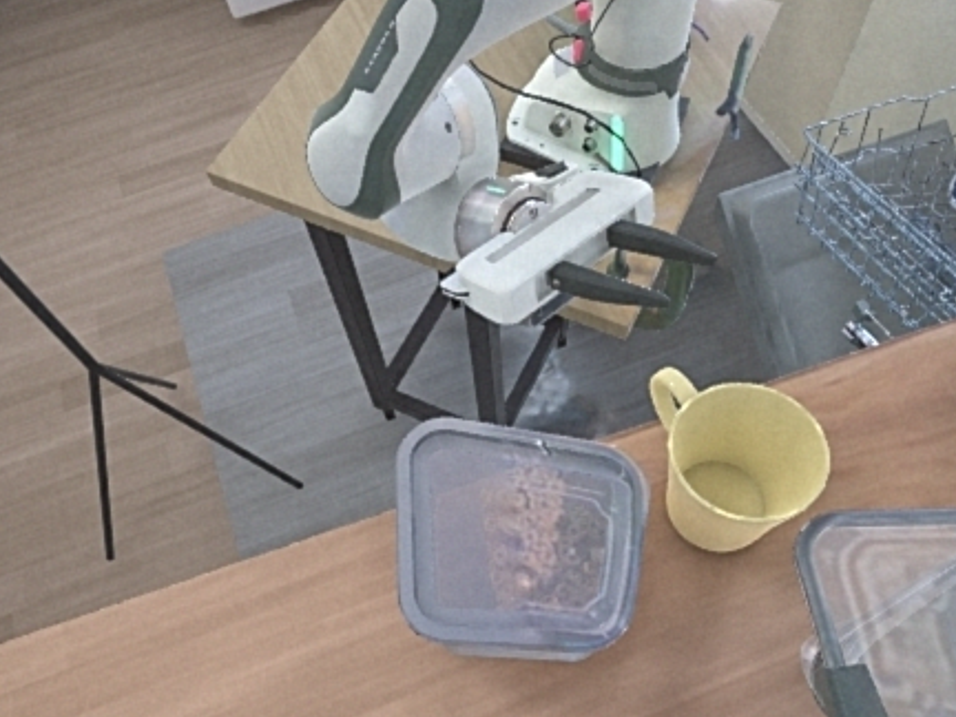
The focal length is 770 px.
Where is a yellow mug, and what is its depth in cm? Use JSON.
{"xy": [769, 461], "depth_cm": 60.3}
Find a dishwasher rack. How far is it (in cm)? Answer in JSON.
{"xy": [950, 284], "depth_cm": 115.1}
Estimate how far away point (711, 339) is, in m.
1.78
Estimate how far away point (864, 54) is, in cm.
153.5
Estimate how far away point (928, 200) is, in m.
1.33
